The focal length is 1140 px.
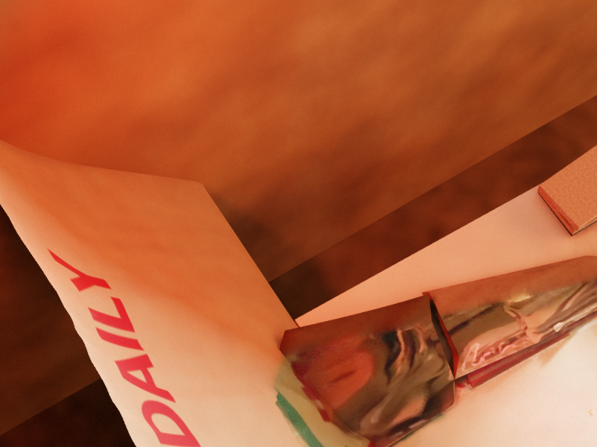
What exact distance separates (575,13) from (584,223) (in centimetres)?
73.8

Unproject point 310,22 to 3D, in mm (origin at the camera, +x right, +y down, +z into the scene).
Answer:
(23, -396, 2241)

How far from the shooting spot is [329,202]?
299.4cm

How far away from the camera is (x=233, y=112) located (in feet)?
7.743

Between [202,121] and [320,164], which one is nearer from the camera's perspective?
[202,121]

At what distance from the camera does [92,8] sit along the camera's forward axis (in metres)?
1.850

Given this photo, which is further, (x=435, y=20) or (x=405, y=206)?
(x=405, y=206)

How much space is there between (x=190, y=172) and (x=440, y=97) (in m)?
0.729

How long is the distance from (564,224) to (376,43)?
1.824 feet

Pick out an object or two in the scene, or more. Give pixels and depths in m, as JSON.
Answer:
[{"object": "shiny brown packet", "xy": [399, 356], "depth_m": 2.275}]

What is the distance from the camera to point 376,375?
2266 mm

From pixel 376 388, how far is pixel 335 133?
0.695 metres

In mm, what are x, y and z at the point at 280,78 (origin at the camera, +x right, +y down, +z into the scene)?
(-37, -300, 2351)

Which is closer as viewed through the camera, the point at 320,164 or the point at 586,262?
the point at 586,262

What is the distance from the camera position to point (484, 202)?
328.9 cm

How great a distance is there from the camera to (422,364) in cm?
228.6

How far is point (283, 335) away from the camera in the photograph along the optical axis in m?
2.251

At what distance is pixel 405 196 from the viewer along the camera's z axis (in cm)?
324.9
